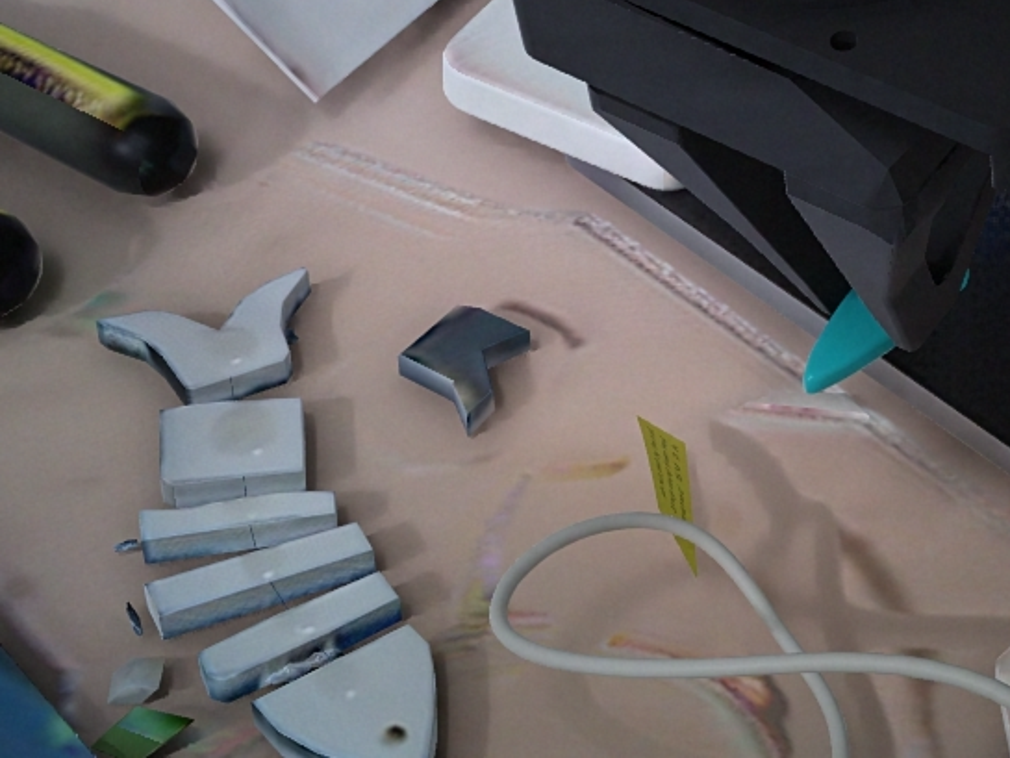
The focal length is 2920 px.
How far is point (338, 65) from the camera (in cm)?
62.6
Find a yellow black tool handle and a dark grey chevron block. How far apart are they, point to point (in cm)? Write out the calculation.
Yellow black tool handle: at (152, 130), depth ≈ 59.5 cm
Dark grey chevron block: at (458, 340), depth ≈ 56.6 cm
Gap in the image plane ≈ 7.7 cm
Depth gap = 59.5 - 56.6 = 2.9 cm
Total distance = √(gap in the image plane² + depth gap²) = √(7.7² + 2.9²) = 8.2 cm
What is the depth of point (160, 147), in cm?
59.6
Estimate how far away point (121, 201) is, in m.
0.608
